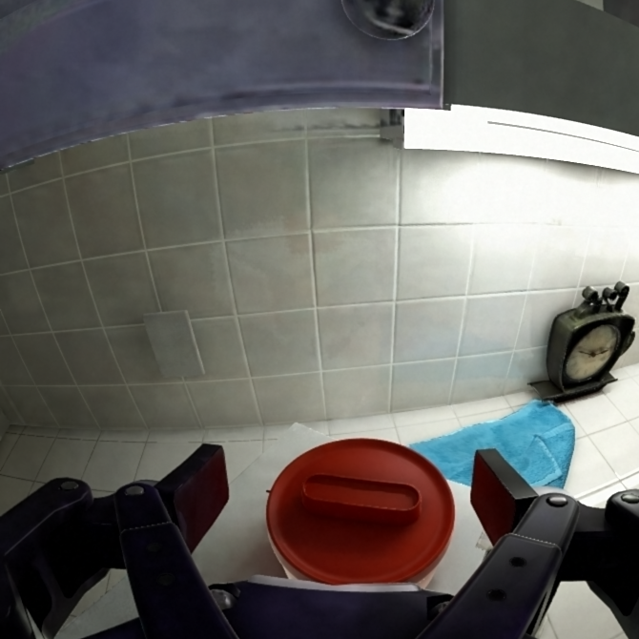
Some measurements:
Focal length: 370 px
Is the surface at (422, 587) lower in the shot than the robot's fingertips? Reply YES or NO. YES
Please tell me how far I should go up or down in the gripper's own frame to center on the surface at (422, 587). down: 129mm
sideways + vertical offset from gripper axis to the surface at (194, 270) left: 221mm / up: 98mm
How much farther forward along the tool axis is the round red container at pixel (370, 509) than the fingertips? around 69mm
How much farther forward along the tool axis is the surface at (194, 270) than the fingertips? around 329mm
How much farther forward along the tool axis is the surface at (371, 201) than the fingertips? around 330mm
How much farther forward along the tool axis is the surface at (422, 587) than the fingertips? around 65mm
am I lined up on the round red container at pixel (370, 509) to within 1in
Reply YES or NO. NO
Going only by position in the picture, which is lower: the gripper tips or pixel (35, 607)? pixel (35, 607)
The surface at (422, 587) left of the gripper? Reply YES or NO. NO
